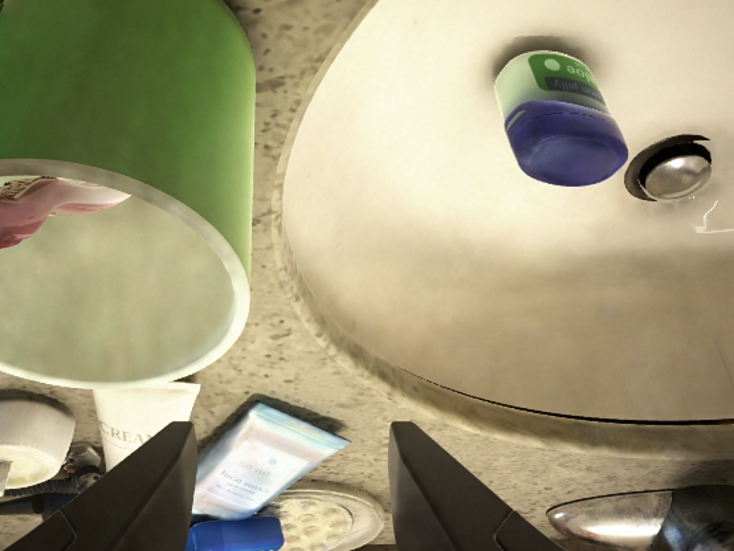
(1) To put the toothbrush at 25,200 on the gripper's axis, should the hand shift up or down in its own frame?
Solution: Up.
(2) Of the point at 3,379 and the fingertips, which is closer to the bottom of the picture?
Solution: The fingertips.
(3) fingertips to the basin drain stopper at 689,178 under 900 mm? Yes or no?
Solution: Yes.
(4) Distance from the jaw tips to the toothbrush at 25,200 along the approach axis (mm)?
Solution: 18 mm.
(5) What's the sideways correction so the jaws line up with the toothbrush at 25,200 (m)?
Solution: 0.046 m to the left.
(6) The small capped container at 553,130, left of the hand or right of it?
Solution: Right.
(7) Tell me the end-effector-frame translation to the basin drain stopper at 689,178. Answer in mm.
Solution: 217 mm to the right; 83 mm down; 310 mm forward.
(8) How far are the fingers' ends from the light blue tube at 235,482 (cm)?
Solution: 26.5 cm.
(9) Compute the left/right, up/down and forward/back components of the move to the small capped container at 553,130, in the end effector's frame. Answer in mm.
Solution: 106 mm to the right; 21 mm down; 216 mm forward.
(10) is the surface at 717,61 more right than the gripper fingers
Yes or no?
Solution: Yes.
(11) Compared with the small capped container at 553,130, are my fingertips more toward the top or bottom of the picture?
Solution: Bottom.
